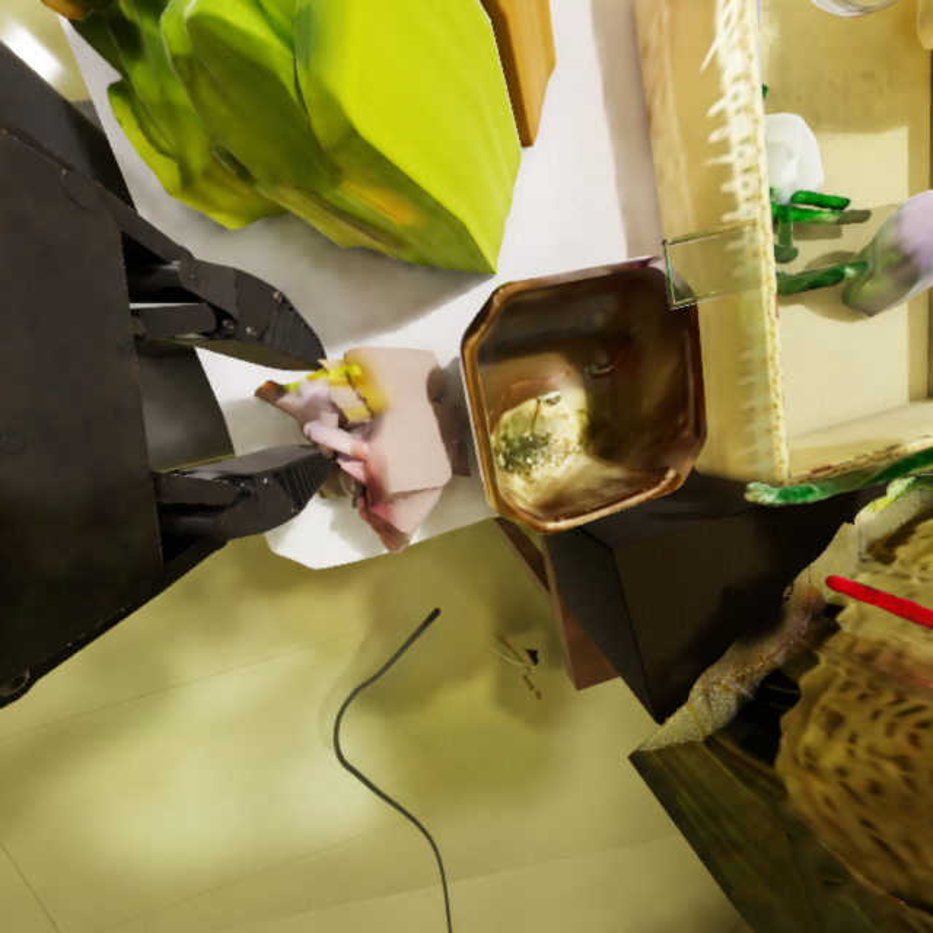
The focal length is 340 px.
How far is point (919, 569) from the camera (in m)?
0.205
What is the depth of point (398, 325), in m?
0.210
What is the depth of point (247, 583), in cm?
78.3
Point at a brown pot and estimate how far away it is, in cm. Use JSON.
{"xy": [550, 443], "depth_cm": 22.8}
